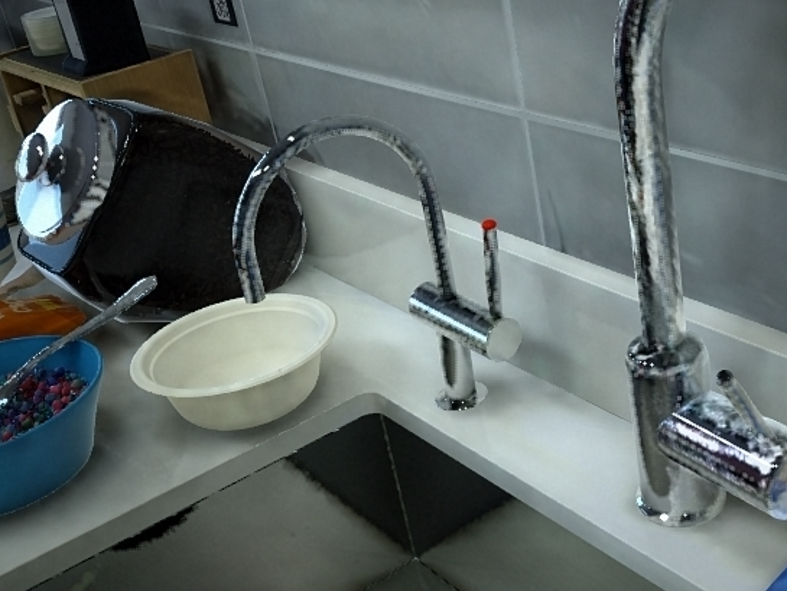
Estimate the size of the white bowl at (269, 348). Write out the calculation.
Physical span ≈ 13.5 cm
Opposite edges: (147, 390), (333, 337)
Span in pixels = √((333 − 147)² + (390 − 337)²) = 193 px
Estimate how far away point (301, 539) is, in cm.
88.8
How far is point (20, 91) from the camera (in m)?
1.260
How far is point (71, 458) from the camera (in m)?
0.818
